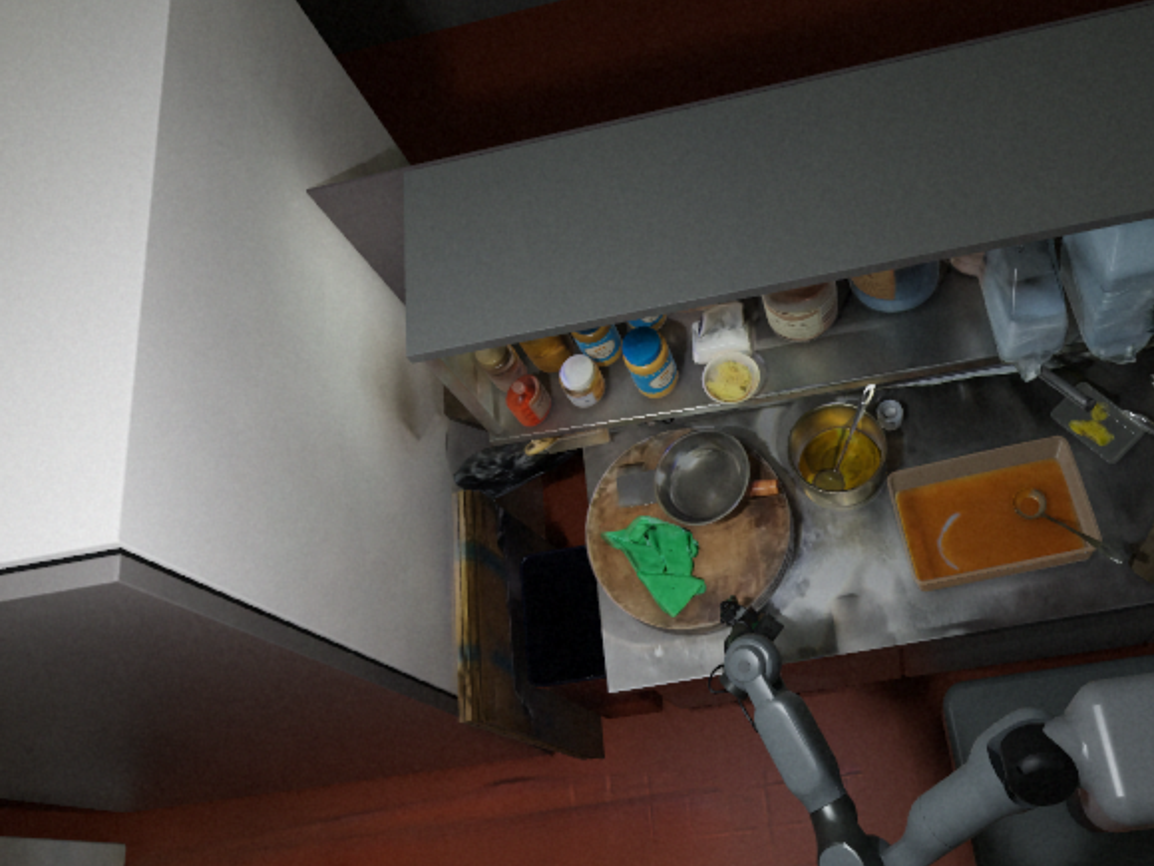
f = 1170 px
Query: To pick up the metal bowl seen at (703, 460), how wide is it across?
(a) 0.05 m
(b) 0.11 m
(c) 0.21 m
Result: (c) 0.21 m
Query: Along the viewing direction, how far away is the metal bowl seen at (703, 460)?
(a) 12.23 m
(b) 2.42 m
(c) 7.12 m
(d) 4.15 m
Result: (b) 2.42 m
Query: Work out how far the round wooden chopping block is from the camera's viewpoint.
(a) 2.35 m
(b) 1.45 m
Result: (a) 2.35 m
